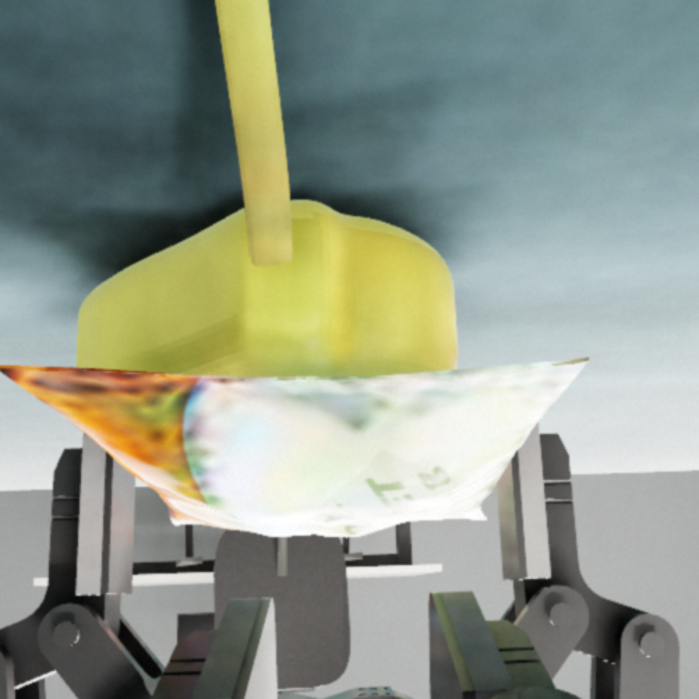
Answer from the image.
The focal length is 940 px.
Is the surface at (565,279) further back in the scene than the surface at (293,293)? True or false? True
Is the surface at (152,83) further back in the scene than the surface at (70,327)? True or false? False
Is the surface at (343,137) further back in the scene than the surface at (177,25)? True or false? True
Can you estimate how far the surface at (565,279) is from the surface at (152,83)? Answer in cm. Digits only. 12.7
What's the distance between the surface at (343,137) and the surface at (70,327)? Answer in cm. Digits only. 13.1
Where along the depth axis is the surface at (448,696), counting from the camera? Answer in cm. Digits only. 13.1
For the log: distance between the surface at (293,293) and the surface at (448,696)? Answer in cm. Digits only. 7.3
